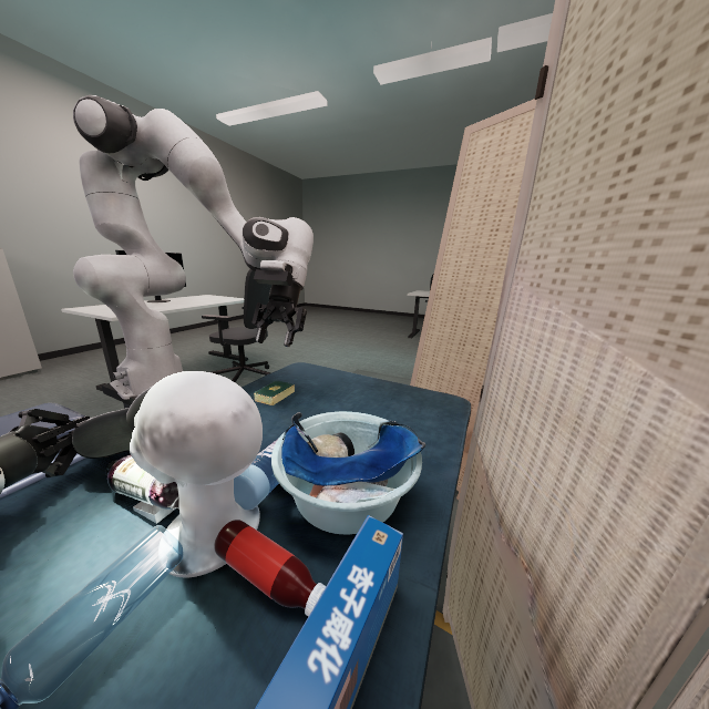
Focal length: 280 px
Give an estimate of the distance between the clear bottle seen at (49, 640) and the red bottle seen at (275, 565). 211 mm
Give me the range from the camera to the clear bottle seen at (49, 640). 272 mm
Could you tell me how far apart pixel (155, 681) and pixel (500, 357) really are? 731 mm
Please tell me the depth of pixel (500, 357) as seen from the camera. 658 mm
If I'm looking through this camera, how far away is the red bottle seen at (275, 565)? 349 mm
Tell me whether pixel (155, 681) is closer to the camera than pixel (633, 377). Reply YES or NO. YES
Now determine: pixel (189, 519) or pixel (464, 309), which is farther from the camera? Pixel (464, 309)
